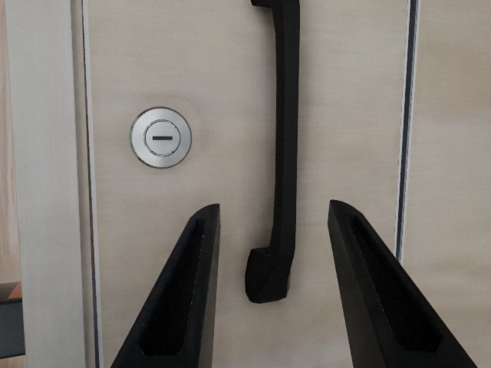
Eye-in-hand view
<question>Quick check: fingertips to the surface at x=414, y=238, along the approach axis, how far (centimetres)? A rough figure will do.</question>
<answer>around 6 cm</answer>
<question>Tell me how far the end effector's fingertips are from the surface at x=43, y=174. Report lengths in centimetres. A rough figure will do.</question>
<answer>around 8 cm</answer>
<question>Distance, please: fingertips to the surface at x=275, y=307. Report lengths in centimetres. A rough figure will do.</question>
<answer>around 7 cm</answer>
